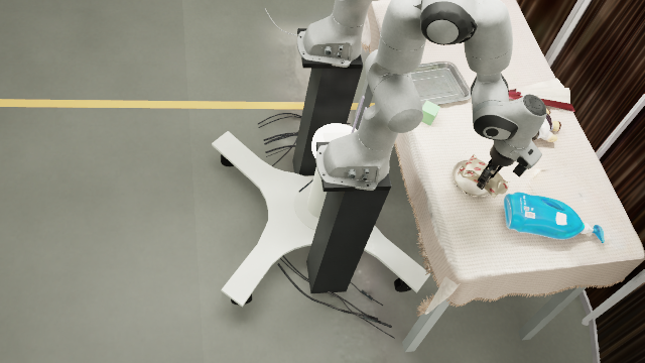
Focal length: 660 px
Input: the depth at the green cube at (429,111)?
A: 4 ft B: 2 ft C: 7 ft D: 13 ft
Output: C: 7 ft
Input: how far away is the blue pump bottle at (564,225) from the green cube at (429,111)
A: 11 ft B: 2 ft C: 6 ft D: 3 ft
Output: B: 2 ft
Input: How far does the surface at (441,94) sit from the surface at (382,61)?
A: 4 ft B: 2 ft
Output: B: 2 ft
Input: At what distance from the camera does the blue pump bottle at (564,225) appear?
A: 6 ft B: 21 ft C: 12 ft
Output: A: 6 ft
Input: For this image, is the surface at (342,231) less than 3 ft away from the camera?
A: Yes B: No
Output: B: No
Input: Next, the distance between the surface at (342,231) and the surface at (329,68).
A: 3 ft B: 2 ft
Output: B: 2 ft
Input: Say which is more distant from the camera: the surface at (382,61) or the surface at (329,68).
A: the surface at (329,68) B: the surface at (382,61)
Output: A: the surface at (329,68)
